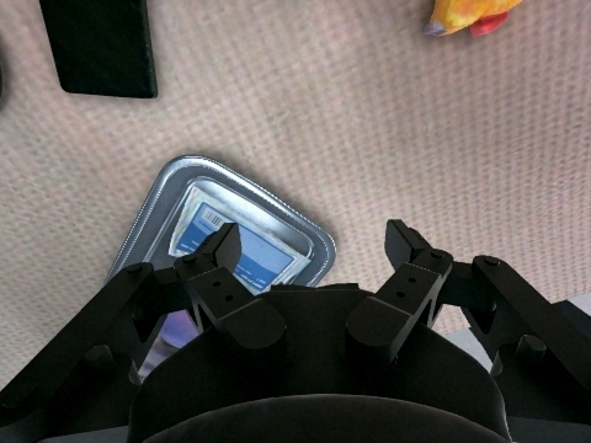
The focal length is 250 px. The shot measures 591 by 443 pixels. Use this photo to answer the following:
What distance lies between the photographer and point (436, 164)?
246mm

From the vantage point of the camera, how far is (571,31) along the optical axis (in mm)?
198

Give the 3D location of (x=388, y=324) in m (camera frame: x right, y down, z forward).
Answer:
(0.023, 0.024, 0.059)

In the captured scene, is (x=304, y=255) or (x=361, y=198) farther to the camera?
(x=304, y=255)

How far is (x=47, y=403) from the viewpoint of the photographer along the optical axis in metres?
0.06

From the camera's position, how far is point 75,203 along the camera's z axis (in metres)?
0.27

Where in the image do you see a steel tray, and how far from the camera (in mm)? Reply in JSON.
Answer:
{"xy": [243, 197], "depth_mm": 263}

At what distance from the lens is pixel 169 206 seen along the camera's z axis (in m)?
0.26

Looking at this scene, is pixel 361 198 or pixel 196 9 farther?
pixel 361 198

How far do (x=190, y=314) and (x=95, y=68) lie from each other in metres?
0.22

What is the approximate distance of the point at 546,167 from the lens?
0.24 m

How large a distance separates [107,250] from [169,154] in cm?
13.3

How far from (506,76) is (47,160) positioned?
1.394ft

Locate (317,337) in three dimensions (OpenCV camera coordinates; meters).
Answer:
(0.006, 0.031, 0.068)

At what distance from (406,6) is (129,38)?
217 mm

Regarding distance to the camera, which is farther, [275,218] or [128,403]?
[275,218]

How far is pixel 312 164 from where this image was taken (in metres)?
0.25

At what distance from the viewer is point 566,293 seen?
31.2 cm
